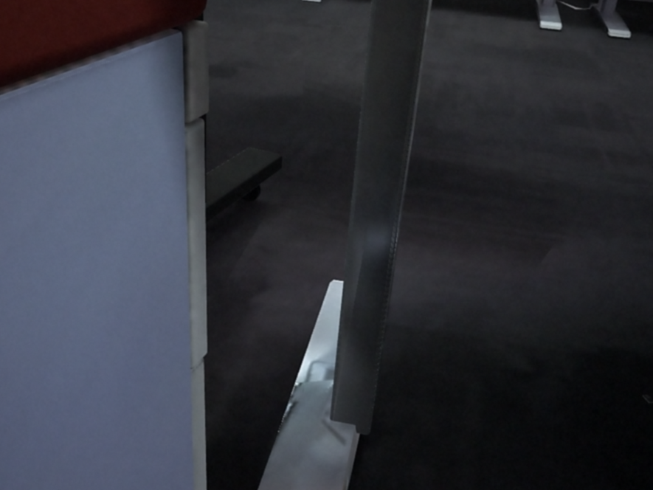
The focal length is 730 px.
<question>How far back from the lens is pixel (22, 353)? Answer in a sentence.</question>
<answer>The scene depth at pixel (22, 353) is 27.8cm.</answer>
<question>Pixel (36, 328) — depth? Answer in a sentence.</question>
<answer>Pixel (36, 328) appears at a camera distance of 28.2cm.</answer>
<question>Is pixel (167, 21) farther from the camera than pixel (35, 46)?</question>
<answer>Yes.</answer>
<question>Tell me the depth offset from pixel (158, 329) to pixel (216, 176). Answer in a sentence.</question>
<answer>The offset in depth of pixel (216, 176) relative to pixel (158, 329) is 85.1cm.</answer>
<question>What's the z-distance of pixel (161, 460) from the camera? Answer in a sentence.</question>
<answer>The depth of pixel (161, 460) is 41.4cm.</answer>
